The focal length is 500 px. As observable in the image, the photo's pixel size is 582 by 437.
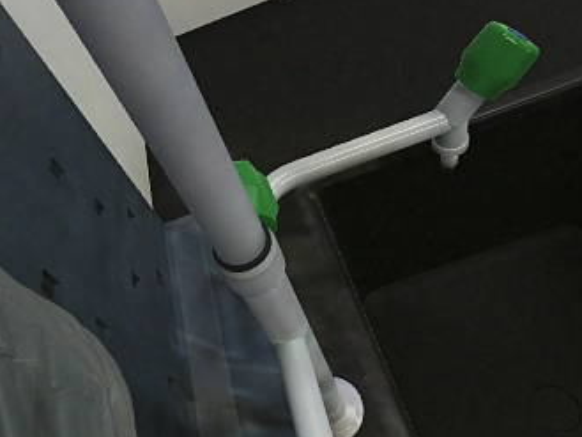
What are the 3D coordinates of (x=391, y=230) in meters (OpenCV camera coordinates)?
(0.147, 0.016, 0.753)

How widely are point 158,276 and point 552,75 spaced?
1.743 feet

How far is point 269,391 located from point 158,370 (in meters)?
0.106

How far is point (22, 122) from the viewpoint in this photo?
0.296 metres

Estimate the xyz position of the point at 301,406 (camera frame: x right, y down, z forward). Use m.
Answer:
(0.005, 0.099, 0.274)

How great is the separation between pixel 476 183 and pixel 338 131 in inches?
8.63

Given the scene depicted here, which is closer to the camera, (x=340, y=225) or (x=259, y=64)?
(x=340, y=225)

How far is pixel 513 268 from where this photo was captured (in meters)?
0.840

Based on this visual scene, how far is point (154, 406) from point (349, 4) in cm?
69.4

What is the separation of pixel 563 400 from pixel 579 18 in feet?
1.689

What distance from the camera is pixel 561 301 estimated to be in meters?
0.797

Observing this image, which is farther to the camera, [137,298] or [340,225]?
[340,225]

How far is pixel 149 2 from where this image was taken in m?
0.125

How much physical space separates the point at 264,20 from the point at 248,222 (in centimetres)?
72.4

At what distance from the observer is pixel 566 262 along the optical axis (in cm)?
82.8

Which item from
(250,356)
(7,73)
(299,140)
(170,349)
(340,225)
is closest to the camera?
(7,73)

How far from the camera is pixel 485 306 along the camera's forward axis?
81.5 cm

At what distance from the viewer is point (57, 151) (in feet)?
1.096

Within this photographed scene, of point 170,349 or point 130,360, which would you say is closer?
point 130,360

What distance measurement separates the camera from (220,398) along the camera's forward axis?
1.455ft

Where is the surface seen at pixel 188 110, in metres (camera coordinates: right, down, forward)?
(-0.032, -0.034, 0.152)

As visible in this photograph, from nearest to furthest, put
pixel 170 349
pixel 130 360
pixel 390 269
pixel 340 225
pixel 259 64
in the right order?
pixel 130 360 < pixel 170 349 < pixel 340 225 < pixel 259 64 < pixel 390 269

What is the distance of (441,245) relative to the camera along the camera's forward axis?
816 mm
